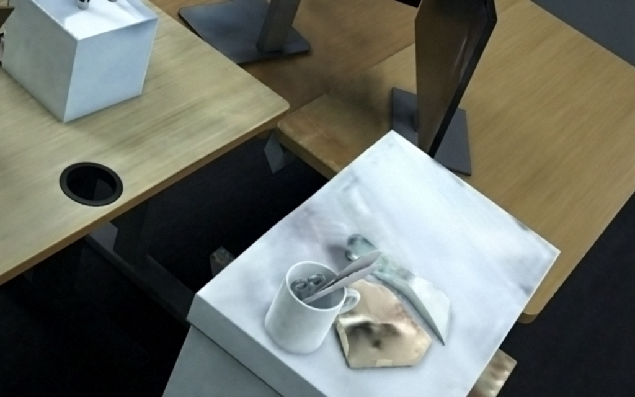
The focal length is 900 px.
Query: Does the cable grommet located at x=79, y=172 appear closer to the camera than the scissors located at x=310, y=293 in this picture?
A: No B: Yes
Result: A
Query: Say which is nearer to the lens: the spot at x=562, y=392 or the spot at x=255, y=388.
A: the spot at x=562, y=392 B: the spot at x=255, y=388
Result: B
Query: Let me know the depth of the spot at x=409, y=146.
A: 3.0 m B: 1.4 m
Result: B
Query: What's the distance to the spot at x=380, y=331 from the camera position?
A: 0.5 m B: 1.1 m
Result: B
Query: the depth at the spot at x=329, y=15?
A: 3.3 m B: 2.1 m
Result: B
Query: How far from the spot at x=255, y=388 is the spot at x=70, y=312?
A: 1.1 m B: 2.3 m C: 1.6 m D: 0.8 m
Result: A
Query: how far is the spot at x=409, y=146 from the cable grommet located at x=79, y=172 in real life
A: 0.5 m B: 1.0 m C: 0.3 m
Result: A
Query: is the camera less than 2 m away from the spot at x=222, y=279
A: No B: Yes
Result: B
